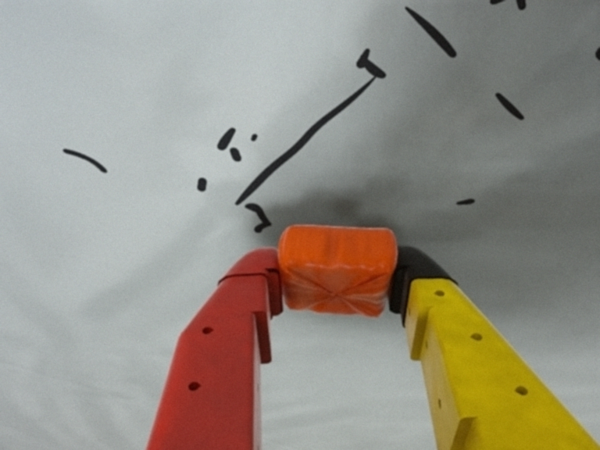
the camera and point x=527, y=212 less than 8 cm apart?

no

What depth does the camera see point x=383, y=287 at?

It's about 9.3 cm away.

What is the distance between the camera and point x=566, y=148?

Depth: 9.5 cm.

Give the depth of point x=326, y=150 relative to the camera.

Maybe 9.9 cm.

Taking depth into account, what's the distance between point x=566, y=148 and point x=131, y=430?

roughly 23.5 cm

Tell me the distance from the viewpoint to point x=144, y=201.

Its depth is about 11.4 cm.

